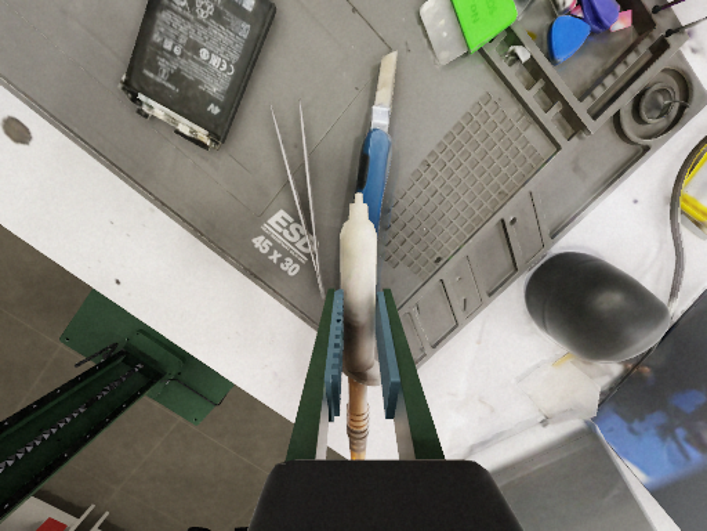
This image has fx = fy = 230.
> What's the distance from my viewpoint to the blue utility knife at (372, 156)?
Along the camera's viewing axis, the blue utility knife at (372, 156) is 14.2 centimeters out.
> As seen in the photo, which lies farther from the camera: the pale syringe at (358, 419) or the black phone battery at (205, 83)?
Out of the pale syringe at (358, 419) and the black phone battery at (205, 83), the one further from the camera is the black phone battery.
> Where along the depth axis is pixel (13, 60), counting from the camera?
From the viewpoint of this photo, pixel (13, 60) is 13.8 centimeters away.
